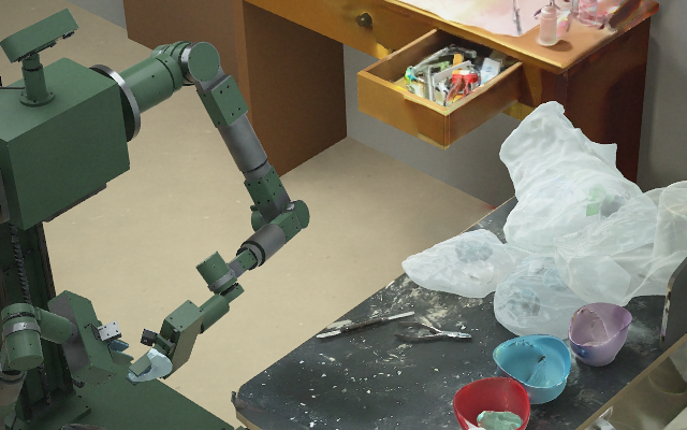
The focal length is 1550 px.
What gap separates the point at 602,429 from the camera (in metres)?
3.321

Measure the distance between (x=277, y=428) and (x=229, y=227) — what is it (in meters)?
2.089

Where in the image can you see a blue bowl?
(546, 364)

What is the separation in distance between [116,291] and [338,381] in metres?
1.842

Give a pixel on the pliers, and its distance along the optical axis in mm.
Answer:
(459, 337), 2729 mm

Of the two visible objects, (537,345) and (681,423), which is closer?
(537,345)

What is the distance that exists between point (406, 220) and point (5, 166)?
192.7 centimetres

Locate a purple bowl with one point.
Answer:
(589, 326)

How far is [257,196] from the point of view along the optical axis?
328.9cm

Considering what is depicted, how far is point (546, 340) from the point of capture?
2.629 m

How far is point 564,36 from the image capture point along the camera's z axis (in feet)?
12.281

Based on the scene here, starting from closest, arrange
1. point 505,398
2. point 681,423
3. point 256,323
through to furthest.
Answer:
point 505,398 < point 681,423 < point 256,323

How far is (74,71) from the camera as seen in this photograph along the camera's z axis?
302.3 cm

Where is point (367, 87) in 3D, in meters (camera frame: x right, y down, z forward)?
(0.058, -0.306, 3.718)

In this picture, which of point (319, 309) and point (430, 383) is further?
point (319, 309)

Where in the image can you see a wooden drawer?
[437, 104]

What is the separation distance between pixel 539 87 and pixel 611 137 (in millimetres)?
365

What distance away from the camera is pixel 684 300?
2667 millimetres

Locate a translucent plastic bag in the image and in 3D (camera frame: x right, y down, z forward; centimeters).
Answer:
(479, 273), at (25.0, 10.8, 284.6)

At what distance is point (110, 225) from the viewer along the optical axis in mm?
4652

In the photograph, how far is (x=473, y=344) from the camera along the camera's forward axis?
2.723 meters

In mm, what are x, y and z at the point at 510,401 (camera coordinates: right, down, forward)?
(275, 307, 2553)
